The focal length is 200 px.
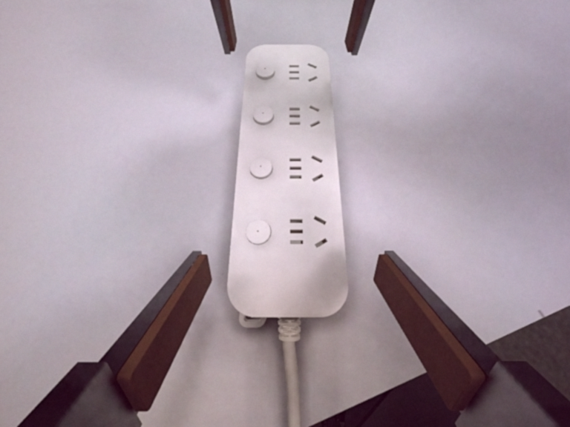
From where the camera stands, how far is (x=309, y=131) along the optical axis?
13.7cm

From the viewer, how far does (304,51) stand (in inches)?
6.27

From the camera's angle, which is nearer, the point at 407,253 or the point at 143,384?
the point at 143,384

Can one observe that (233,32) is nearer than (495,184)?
Yes

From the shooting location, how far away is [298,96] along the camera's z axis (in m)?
0.146

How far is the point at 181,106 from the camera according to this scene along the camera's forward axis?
0.602 ft

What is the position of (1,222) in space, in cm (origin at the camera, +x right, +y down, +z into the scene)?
(-21.5, 0.7, 14.8)

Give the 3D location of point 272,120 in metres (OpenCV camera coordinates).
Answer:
(-0.009, -0.067, 0.140)

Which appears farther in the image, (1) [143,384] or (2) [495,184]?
(2) [495,184]

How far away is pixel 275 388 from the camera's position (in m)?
0.119

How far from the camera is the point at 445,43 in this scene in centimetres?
20.8

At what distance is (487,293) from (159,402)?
223 mm

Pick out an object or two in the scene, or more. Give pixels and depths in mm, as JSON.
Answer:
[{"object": "white power strip", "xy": [266, 256], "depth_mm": 112}]

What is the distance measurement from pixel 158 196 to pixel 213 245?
0.062 metres

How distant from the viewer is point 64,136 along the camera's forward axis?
0.563 feet

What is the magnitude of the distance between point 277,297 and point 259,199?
5.8 centimetres

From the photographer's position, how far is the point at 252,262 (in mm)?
111

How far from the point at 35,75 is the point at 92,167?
130 millimetres
